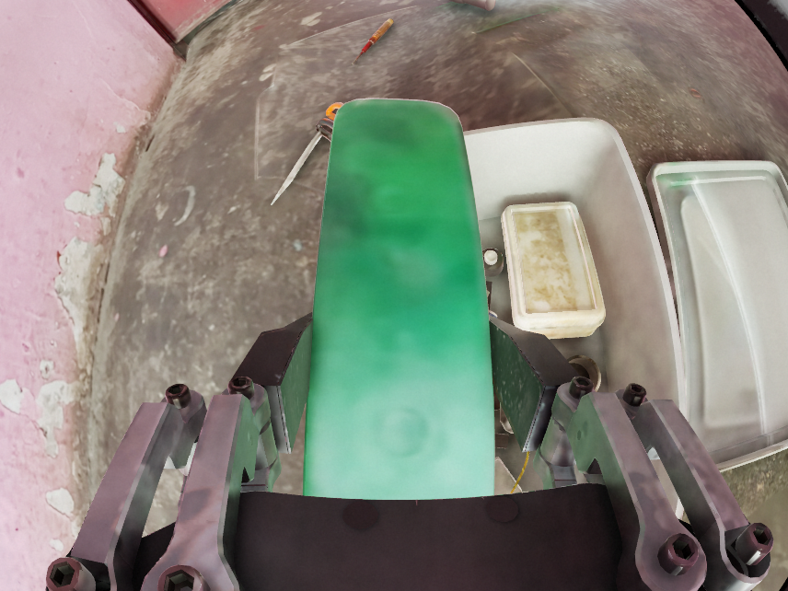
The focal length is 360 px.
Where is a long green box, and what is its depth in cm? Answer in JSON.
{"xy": [404, 401], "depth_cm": 10.5}
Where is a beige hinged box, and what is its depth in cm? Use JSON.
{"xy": [550, 307], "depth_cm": 20.0}
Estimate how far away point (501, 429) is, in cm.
22.9
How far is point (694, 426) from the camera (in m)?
0.175
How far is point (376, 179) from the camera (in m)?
0.130
